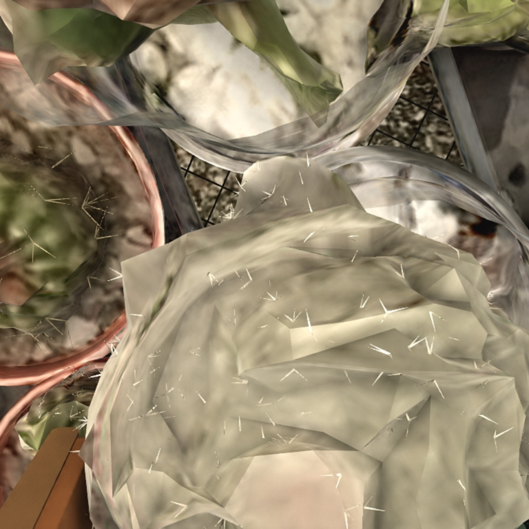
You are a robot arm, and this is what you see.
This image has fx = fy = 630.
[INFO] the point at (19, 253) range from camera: 17.1 centimetres
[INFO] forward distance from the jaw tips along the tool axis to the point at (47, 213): 8.6 centimetres
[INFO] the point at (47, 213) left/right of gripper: Left
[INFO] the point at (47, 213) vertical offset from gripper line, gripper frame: 0.7 centimetres up
